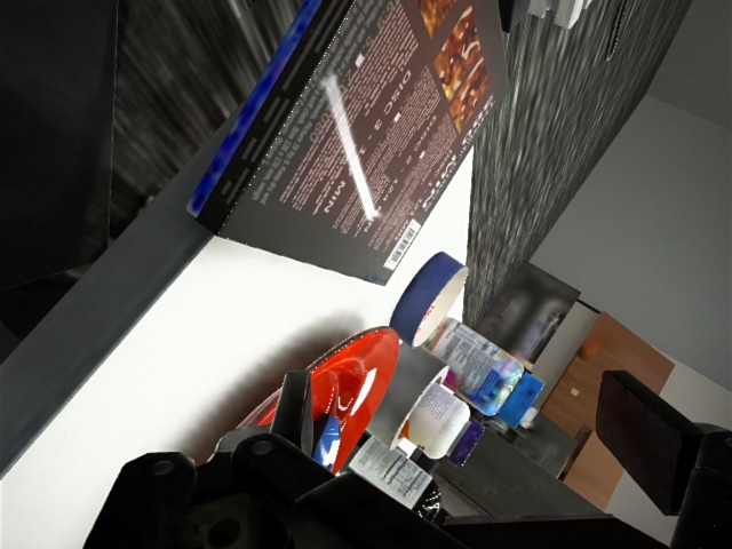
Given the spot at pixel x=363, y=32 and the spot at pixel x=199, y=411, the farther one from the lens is the spot at pixel x=199, y=411.
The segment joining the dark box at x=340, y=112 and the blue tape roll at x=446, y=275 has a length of 26.1cm.
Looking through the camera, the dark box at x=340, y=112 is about 17.0cm away.
